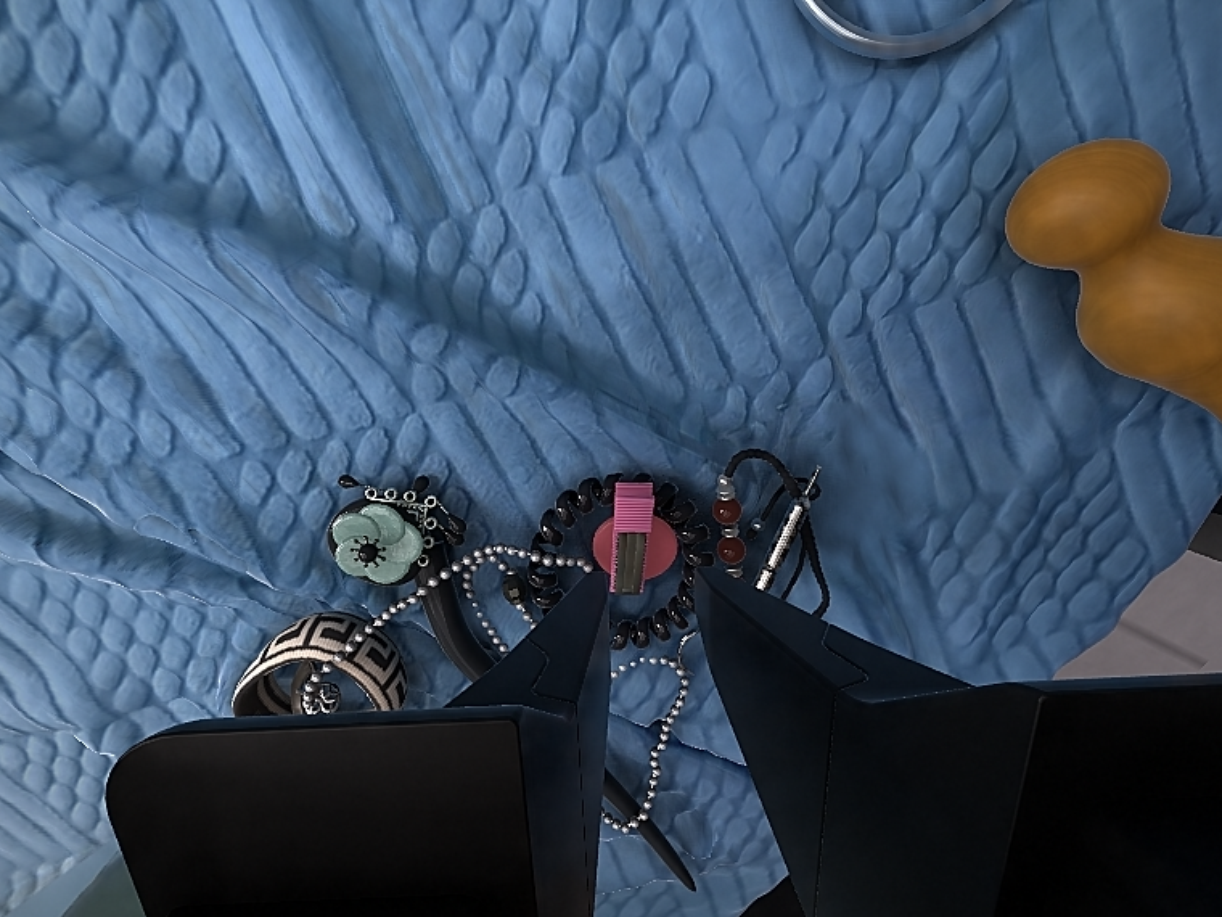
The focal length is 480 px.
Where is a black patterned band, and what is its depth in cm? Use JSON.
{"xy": [315, 636], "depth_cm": 13.9}
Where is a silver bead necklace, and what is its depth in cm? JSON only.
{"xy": [518, 589], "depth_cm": 14.0}
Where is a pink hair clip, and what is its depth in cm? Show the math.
Location: (631, 552)
Edge pixels: (593, 554), (665, 521)
Size in the image = √((665 − 593)² + (554 − 521)²) = 79 px
Actual size ≈ 2.3 cm
Depth = focal length × actual size ÷ size in the image = 480 × 2.3 ÷ 79 = 14.0 cm
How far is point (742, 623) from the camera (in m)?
0.077
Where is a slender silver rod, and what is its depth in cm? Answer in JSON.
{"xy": [790, 528], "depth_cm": 13.1}
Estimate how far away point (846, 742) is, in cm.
5.2
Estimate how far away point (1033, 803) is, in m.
0.033
